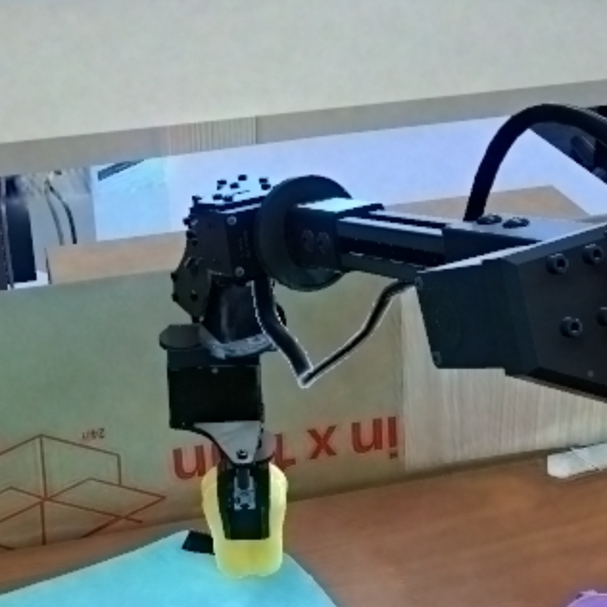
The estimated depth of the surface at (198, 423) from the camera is 61.6 centimeters.
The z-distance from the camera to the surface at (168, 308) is 73.0 centimeters.
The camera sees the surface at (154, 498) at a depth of 76.9 centimeters.
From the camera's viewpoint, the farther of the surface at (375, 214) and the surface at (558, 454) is the surface at (558, 454).
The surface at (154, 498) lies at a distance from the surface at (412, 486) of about 16.9 centimeters.
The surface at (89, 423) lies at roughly 74.1 centimeters from the camera.
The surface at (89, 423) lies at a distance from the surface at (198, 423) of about 14.7 centimeters.
